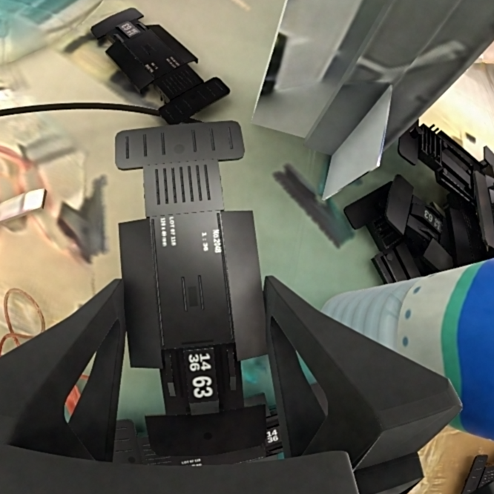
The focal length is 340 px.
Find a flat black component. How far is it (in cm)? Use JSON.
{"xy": [216, 313], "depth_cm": 10.8}
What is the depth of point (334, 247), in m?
0.199
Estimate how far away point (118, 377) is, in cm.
9.9
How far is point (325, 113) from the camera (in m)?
0.179
